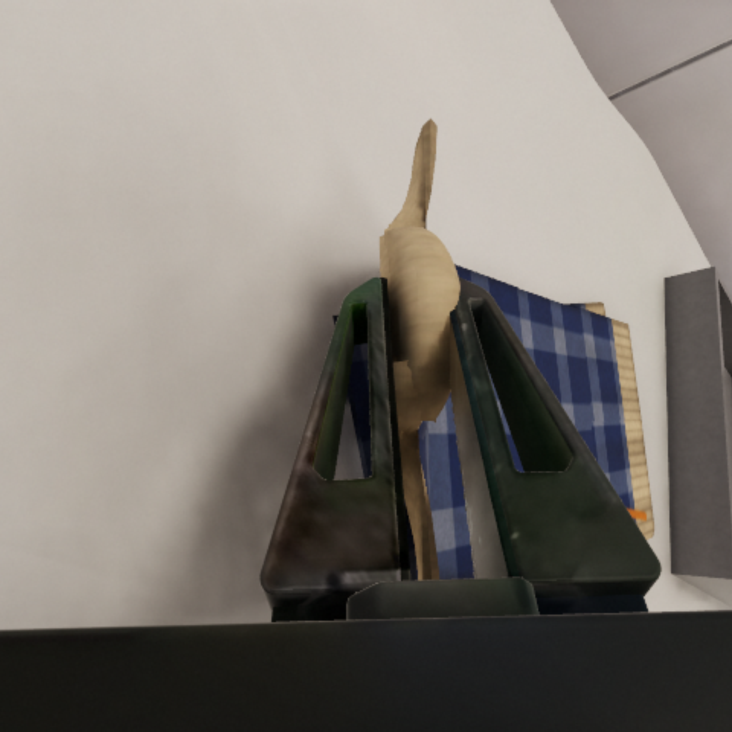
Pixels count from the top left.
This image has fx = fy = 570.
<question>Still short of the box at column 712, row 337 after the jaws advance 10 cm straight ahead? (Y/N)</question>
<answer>Y</answer>
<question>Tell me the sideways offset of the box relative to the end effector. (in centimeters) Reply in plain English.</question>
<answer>26.5 cm to the right, more or less.</answer>
